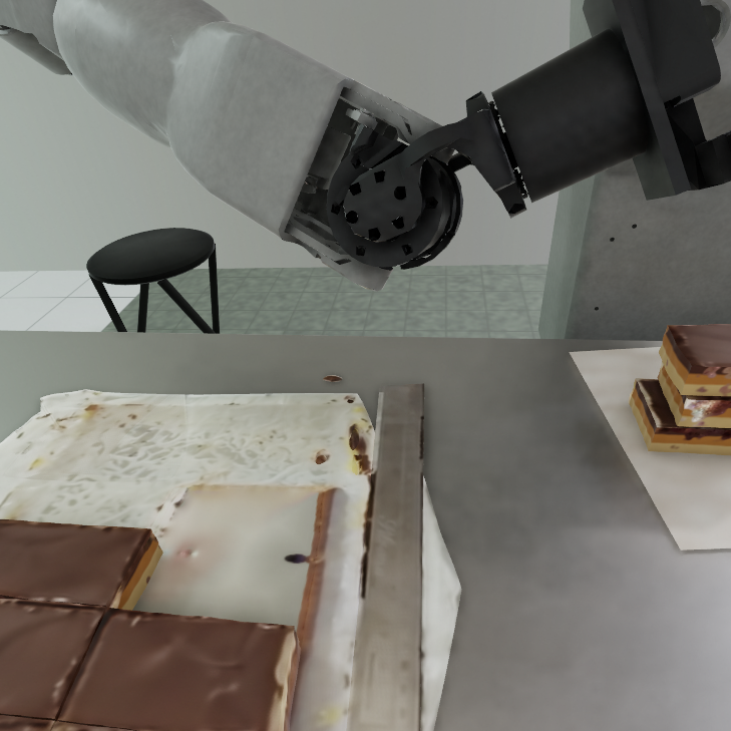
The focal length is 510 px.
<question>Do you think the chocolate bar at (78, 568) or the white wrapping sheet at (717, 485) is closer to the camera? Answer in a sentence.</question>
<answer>The chocolate bar sits closer.</answer>
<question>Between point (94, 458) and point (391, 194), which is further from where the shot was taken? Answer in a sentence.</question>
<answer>It's point (94, 458).</answer>
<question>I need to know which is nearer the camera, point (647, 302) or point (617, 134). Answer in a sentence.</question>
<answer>The nearer one is point (617, 134).</answer>
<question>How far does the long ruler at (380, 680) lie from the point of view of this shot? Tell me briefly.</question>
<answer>Close to 0.252 m.</answer>
